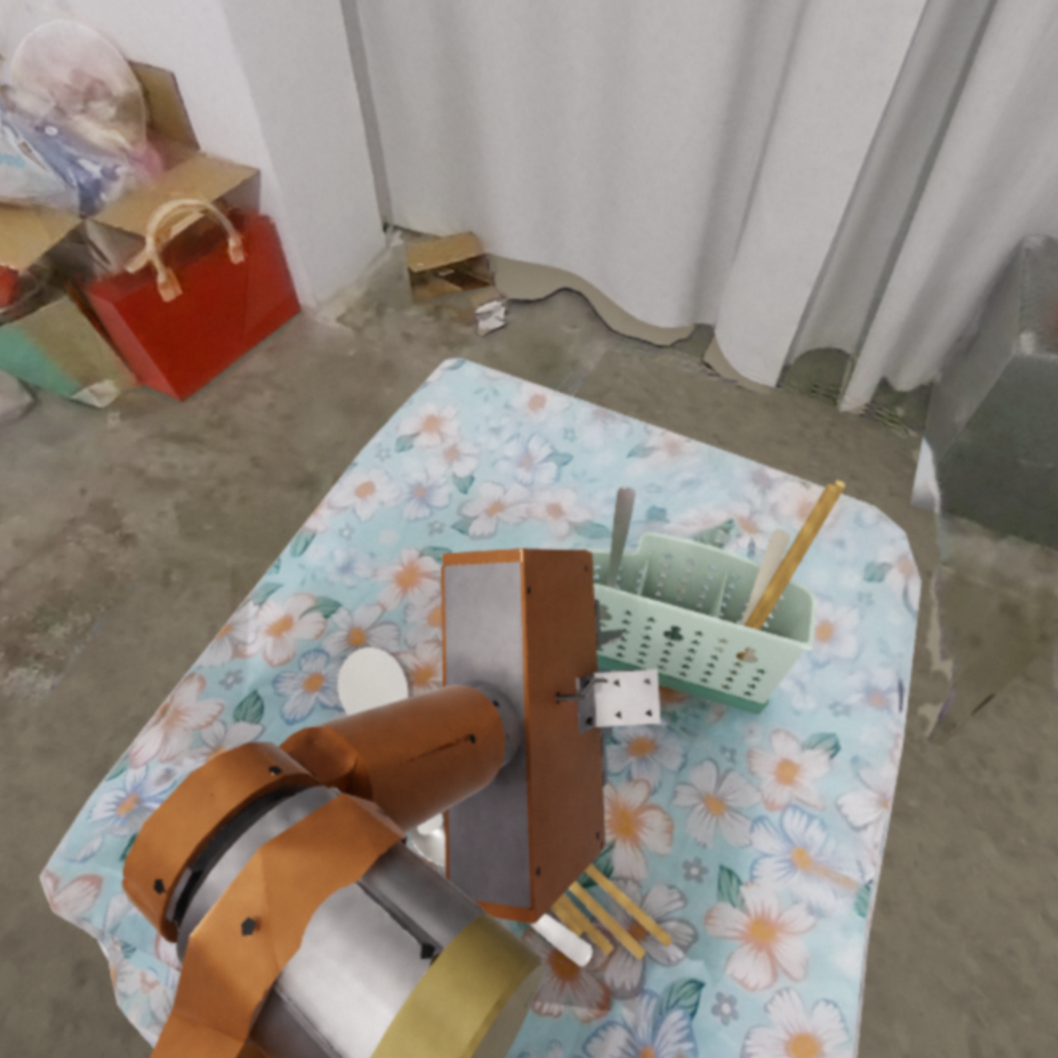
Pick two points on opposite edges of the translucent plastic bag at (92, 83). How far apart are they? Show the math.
Real span ≈ 15.7 cm
Edges: (70, 117), (115, 49)
Apparent span = sqrt((115 - 70)^2 + (117 - 49)^2) = 82 px
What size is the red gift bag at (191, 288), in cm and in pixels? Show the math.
Real span ≈ 40.7 cm
Edges: (116, 347), (274, 224)
Apparent span = sqrt((274 - 116)^2 + (347 - 224)^2) = 200 px
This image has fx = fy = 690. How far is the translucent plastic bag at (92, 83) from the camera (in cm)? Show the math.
Distance = focal length * real span / apparent span = 690 * 15.7 / 82 = 132.1 cm
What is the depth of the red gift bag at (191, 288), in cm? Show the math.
Distance = focal length * real span / apparent span = 690 * 40.7 / 200 = 140.4 cm
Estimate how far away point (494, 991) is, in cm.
14.5
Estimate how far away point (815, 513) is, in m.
0.49
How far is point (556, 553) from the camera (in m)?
0.34
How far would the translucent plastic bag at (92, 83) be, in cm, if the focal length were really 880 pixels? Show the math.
Distance = focal length * real span / apparent span = 880 * 15.7 / 82 = 168.5 cm
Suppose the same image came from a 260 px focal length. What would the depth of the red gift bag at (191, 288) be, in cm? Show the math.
Distance = focal length * real span / apparent span = 260 * 40.7 / 200 = 52.9 cm
